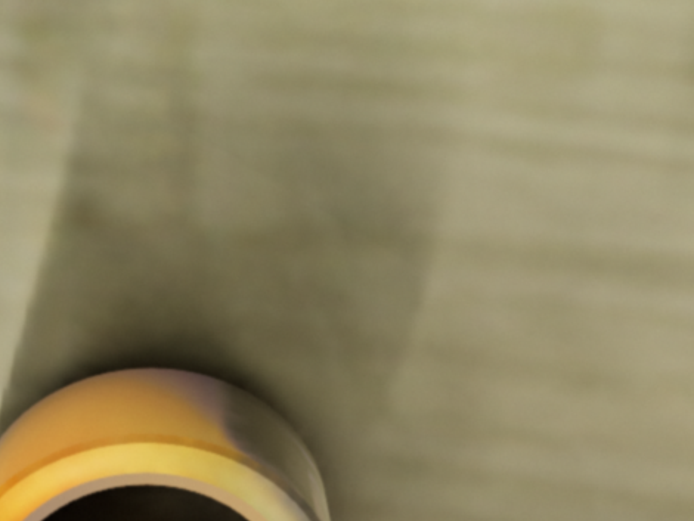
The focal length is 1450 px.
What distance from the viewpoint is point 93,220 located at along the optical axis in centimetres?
18.1

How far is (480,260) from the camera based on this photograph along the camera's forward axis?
188 millimetres

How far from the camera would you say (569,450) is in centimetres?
19.6

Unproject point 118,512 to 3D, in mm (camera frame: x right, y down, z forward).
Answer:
(-31, 34, 193)

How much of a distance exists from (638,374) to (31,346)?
0.08m

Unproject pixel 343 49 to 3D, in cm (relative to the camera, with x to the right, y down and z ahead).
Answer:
(-0.1, -2.5, 17.8)

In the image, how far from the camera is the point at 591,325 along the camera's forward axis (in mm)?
192

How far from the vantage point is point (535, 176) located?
0.18 meters

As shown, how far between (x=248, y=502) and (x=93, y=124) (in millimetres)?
50

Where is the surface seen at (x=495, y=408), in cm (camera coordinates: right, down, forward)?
(1.9, 1.9, 19.4)

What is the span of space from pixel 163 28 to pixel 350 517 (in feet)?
0.23

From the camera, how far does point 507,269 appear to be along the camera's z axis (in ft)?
0.62

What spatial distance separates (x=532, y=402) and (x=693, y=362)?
2.1 cm

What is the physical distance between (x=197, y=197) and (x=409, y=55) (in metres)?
0.03

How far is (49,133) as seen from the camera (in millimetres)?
177

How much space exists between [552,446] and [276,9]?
0.224 feet

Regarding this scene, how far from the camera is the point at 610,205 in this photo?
18.7 cm

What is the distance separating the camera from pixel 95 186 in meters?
0.18
